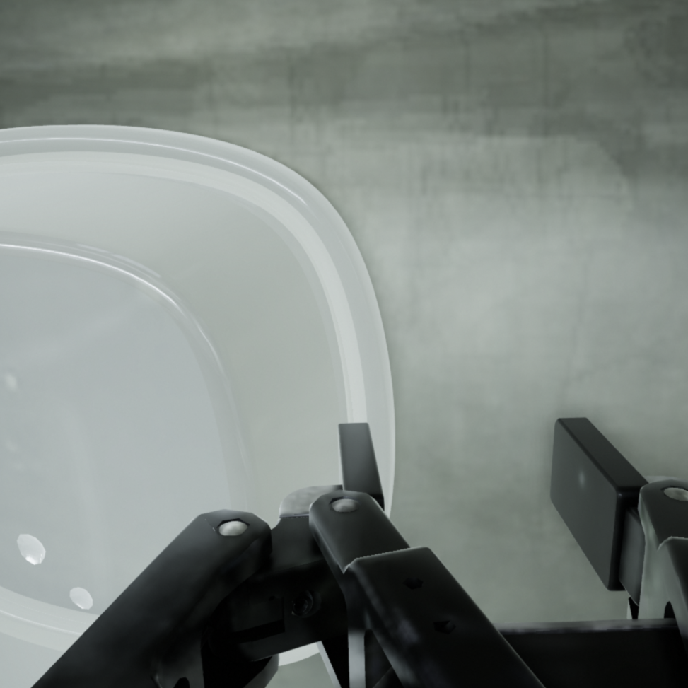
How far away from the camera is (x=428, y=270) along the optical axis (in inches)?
7.35

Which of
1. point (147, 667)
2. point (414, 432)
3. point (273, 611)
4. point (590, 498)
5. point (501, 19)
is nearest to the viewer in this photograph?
point (147, 667)

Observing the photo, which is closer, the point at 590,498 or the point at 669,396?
the point at 590,498

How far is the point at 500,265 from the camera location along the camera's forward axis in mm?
181

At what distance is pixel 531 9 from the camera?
16.2 centimetres

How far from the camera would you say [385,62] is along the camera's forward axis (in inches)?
6.86

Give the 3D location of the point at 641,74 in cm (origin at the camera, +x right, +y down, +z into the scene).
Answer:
(6.6, -5.9, 16.0)

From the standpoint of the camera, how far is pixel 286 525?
0.409ft

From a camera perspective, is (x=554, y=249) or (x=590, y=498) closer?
(x=590, y=498)

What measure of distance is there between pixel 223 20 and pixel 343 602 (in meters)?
0.141

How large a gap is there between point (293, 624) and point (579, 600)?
11.7 centimetres

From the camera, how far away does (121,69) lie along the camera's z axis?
193 millimetres

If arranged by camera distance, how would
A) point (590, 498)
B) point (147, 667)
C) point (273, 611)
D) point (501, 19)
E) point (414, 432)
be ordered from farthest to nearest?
point (414, 432) → point (501, 19) → point (590, 498) → point (273, 611) → point (147, 667)

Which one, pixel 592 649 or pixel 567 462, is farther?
pixel 567 462

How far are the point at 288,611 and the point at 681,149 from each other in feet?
0.425

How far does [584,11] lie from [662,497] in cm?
10.6

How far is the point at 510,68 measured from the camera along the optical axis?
0.548 feet

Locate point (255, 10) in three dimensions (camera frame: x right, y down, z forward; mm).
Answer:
(-22, -81, 177)

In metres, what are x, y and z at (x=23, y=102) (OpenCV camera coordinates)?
(-0.090, -0.068, 0.204)

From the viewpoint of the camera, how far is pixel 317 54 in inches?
7.00

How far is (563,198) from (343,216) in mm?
55

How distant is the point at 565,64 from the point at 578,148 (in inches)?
0.74

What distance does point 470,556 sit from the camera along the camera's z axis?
20.8cm
